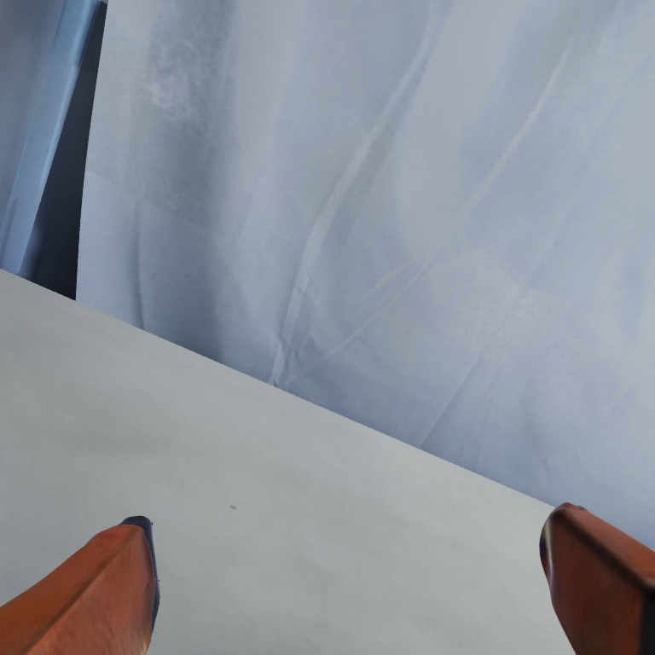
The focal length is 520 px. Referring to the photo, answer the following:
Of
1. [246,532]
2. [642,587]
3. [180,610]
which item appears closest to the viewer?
[642,587]

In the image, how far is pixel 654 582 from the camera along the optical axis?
0.268 ft

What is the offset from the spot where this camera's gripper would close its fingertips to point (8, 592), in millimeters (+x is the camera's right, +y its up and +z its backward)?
(-197, -111, -199)

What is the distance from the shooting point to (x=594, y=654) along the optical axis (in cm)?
9.7

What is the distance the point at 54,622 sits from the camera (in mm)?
77

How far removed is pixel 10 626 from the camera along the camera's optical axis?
76 millimetres

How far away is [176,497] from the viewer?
1.442ft

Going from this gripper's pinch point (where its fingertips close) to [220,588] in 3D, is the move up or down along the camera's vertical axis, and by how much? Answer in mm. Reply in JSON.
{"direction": "down", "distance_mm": 144}

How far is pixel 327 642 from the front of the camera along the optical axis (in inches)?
15.32

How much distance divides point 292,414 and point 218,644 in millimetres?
310

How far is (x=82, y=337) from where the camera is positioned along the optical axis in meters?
0.571

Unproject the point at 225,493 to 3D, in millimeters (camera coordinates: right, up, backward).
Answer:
(-92, -150, -471)

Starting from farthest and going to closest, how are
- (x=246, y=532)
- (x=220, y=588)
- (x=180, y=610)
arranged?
(x=246, y=532), (x=220, y=588), (x=180, y=610)

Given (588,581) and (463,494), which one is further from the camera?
(463,494)

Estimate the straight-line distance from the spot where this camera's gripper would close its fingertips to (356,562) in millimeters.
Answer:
396

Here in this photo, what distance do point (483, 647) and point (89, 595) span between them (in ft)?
1.562

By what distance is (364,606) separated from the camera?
43.5 centimetres

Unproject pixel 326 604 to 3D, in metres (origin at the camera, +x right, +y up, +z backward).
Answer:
(-0.001, -0.222, -0.419)

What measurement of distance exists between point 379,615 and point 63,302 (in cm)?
47.9

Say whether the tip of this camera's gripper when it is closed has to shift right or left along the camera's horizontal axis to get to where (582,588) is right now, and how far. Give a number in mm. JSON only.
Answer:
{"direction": "right", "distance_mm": 43}

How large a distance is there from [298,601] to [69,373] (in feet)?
0.992

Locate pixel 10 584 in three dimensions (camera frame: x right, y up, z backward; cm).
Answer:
(-19.4, -15.7, -31.9)

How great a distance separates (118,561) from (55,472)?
0.360 metres

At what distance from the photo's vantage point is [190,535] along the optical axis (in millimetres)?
414

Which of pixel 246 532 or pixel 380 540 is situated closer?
pixel 246 532

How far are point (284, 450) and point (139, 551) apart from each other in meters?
0.473

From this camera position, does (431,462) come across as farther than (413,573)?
Yes
